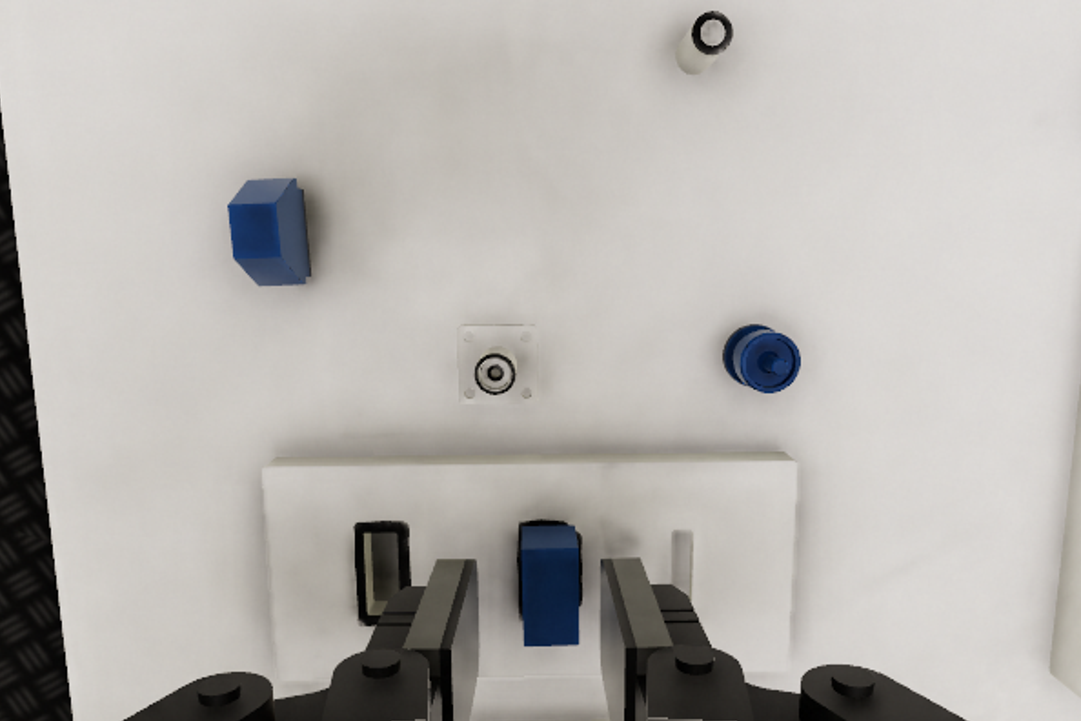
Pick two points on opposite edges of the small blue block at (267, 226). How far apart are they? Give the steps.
True size ~ 2.1 cm
Endpoints: (263, 178), (273, 285)
Apparent size = sqrt((273 - 263)**2 + (285 - 178)**2) = 107 px
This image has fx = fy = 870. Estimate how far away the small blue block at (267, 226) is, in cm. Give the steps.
Distance from the camera = focal length * true size / apparent size = 870 * 2.1 / 107 = 17.1 cm
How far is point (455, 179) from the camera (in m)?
0.18
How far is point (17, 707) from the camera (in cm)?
21.0
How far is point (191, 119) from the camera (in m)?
0.18
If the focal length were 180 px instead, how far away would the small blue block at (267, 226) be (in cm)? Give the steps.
Distance from the camera = focal length * true size / apparent size = 180 * 2.1 / 107 = 3.5 cm
